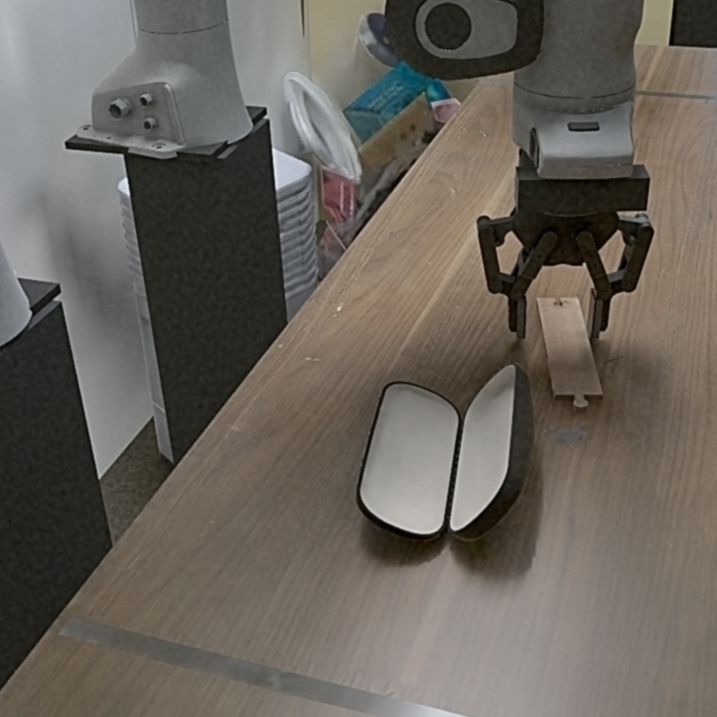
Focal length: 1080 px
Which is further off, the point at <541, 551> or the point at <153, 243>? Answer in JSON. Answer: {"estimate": "point at <153, 243>"}
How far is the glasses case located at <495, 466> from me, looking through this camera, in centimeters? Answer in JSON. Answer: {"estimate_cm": 76.0}
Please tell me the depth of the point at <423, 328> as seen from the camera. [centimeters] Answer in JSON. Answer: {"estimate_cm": 93.4}
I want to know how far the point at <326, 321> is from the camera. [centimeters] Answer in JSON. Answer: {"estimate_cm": 95.2}
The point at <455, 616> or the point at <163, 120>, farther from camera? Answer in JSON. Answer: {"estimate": "point at <163, 120>"}
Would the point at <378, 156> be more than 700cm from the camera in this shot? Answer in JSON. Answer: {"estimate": false}
